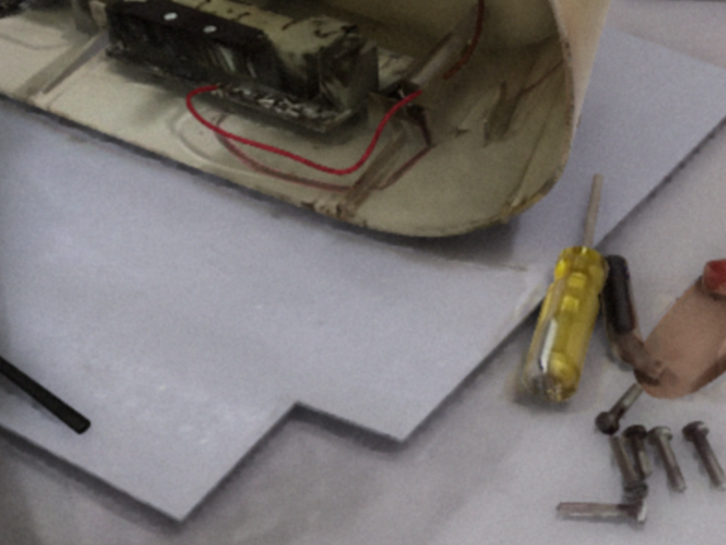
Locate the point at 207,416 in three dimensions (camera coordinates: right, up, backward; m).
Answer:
(-0.042, -0.039, -0.462)

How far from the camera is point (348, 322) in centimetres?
48.8

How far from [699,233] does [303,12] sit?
167mm

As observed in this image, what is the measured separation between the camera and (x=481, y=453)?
1.508 ft

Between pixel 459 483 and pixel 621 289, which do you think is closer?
pixel 459 483

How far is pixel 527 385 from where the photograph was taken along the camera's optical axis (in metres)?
0.47

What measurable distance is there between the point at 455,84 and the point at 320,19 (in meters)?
0.05

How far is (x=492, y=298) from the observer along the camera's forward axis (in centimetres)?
49.3

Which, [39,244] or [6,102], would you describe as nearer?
[39,244]

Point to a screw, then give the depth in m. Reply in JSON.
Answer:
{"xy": [675, 475], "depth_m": 0.448}

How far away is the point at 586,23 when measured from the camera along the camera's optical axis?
46.4cm

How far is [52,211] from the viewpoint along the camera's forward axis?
53.0 cm

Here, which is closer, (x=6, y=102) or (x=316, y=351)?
(x=316, y=351)

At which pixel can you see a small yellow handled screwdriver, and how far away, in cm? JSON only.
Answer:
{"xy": [560, 320], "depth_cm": 47.3}

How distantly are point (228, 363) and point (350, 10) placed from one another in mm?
173

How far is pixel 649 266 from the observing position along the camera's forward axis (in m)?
0.51

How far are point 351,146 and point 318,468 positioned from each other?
0.12 metres

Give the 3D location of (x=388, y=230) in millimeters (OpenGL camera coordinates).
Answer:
(8, 13, -509)

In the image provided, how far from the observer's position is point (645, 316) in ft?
1.63
